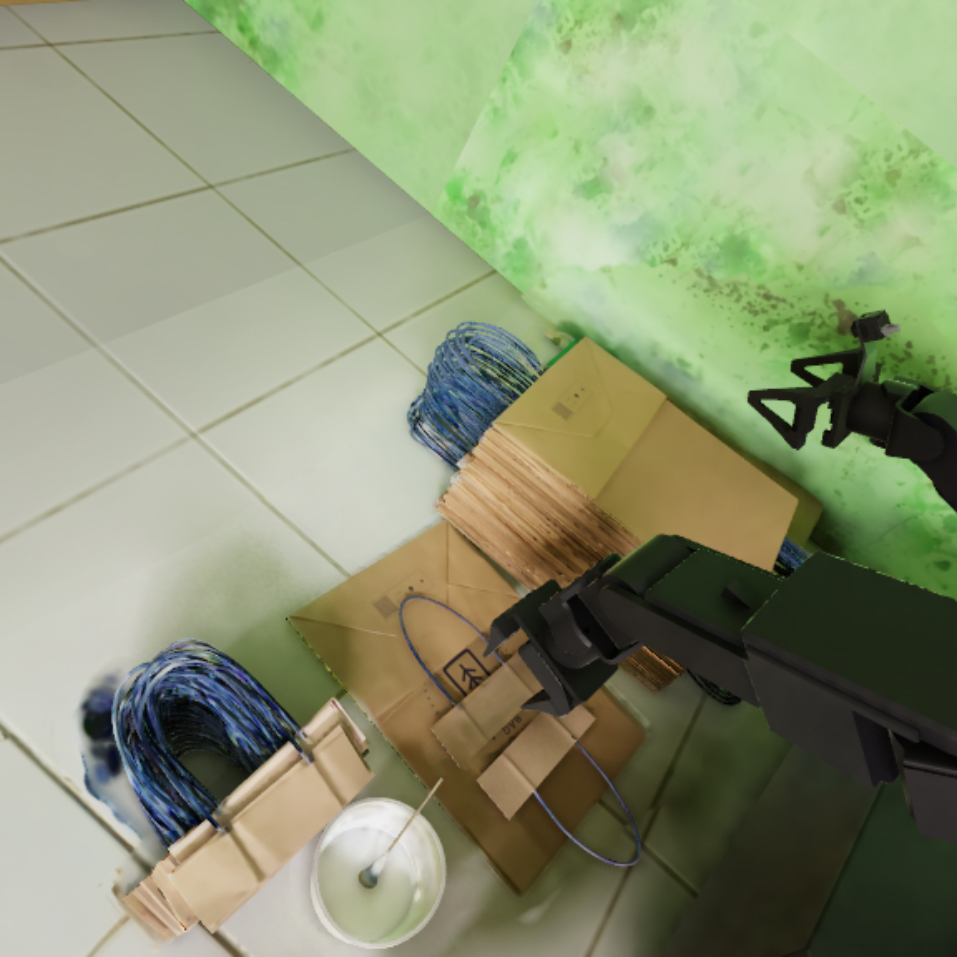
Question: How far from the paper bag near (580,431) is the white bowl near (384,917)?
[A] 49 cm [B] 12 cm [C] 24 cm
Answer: A

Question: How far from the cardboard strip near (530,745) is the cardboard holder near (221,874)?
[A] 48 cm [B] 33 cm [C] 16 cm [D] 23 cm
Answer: B

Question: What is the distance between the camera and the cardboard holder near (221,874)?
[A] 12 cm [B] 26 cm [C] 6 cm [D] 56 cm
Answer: D

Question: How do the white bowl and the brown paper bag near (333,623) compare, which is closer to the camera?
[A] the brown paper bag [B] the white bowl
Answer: B

